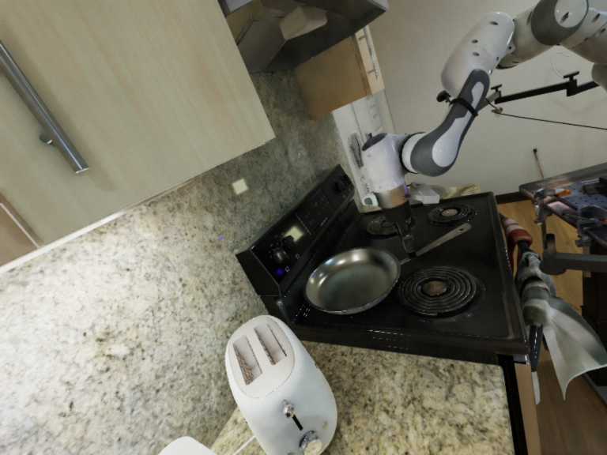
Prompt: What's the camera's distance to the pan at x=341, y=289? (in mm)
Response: 872mm.

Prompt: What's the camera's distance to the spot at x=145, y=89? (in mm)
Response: 321mm.

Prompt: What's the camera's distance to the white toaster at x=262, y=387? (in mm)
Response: 499mm.

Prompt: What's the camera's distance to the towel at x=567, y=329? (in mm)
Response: 684mm.

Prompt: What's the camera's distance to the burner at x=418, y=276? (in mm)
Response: 795mm.

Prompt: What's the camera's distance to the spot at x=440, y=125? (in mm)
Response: 593mm.

